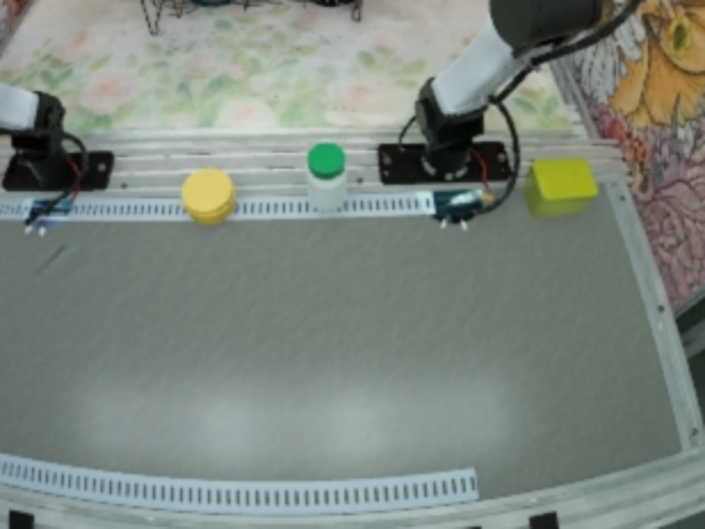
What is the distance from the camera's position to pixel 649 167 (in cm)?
71.3

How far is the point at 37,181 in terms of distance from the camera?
2.322ft

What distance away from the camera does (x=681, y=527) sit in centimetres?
116.5

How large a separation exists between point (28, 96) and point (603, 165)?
87.1 centimetres

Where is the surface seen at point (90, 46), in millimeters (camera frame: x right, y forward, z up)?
(-521, 870, 400)

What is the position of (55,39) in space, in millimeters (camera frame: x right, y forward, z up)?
(-617, 880, 426)

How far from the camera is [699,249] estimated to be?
607mm

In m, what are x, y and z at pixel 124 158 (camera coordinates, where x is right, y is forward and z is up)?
(-0.362, 0.763, 0.155)

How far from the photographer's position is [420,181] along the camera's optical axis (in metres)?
0.743

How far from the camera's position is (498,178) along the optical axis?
0.748 meters

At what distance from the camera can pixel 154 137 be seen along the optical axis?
772 millimetres

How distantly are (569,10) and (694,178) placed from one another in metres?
0.366

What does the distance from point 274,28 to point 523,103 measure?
0.477 m

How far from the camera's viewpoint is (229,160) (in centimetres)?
75.9

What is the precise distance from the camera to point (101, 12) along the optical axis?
919 mm

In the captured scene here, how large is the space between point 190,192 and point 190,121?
16.6 centimetres
